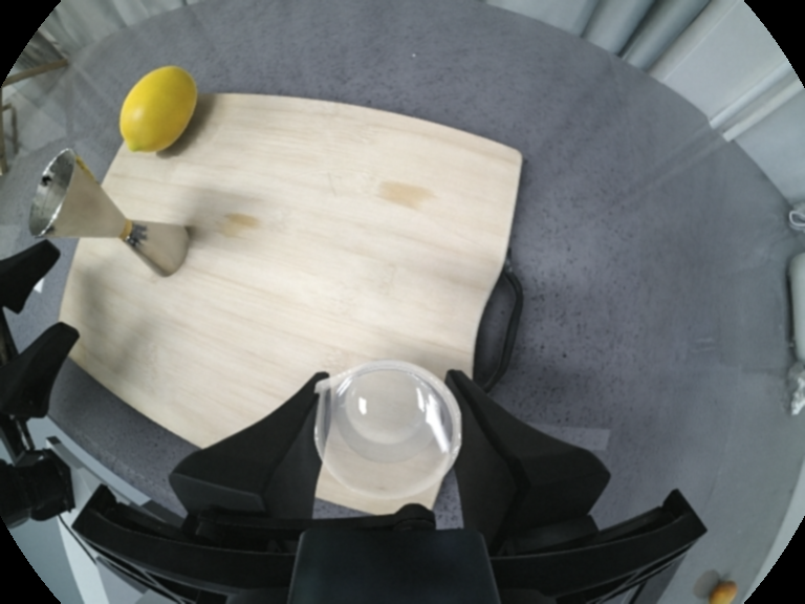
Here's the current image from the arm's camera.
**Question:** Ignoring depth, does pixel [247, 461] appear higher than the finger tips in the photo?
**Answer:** No.

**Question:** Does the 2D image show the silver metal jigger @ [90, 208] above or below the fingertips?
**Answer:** Above.

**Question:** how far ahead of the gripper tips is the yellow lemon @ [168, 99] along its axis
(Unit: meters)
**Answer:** 0.099 m.

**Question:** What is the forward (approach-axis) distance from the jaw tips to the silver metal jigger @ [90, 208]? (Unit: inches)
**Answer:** 0.2 in.

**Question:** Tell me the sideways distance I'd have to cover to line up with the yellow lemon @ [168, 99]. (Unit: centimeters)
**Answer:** Left 16.8 cm.

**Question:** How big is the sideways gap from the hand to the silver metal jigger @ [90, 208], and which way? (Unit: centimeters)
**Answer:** Left 14.8 cm.

